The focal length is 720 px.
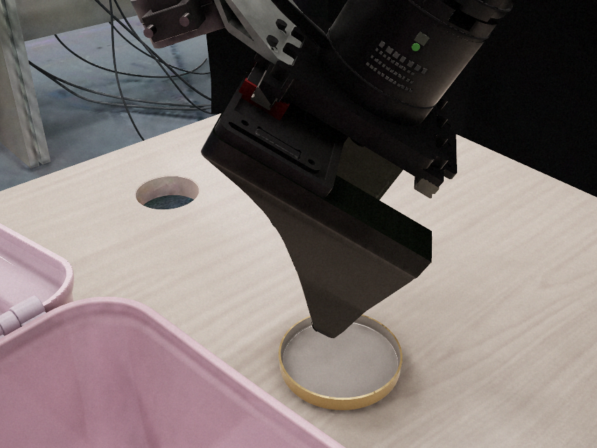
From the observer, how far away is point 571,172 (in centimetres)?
120.8

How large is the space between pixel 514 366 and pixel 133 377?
229 mm

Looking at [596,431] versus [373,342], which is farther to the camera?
[373,342]

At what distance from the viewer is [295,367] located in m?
0.406

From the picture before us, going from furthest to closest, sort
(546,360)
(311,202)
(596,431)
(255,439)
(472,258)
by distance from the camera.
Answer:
(472,258) → (546,360) → (596,431) → (311,202) → (255,439)

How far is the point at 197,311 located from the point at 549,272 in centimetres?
23.7

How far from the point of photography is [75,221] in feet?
1.750

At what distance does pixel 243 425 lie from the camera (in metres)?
0.242

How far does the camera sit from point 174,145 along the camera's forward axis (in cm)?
63.0

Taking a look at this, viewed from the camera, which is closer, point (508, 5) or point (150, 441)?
point (508, 5)

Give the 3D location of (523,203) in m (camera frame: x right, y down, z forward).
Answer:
(0.175, -0.016, 0.555)

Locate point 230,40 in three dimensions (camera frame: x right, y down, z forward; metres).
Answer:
(-0.157, -0.424, 1.675)

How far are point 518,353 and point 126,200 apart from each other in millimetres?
310

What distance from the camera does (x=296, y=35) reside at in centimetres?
31.9

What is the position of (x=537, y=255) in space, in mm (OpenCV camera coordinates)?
(168, 22, 500)

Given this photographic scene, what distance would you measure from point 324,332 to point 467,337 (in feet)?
0.407

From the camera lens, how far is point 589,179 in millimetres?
1186

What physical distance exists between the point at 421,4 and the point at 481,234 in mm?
279

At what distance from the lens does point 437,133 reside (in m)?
0.320

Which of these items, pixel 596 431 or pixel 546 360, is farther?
pixel 546 360

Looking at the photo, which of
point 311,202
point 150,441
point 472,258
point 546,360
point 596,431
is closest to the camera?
point 311,202

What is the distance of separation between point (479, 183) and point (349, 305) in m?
0.288

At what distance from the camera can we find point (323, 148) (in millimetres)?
299
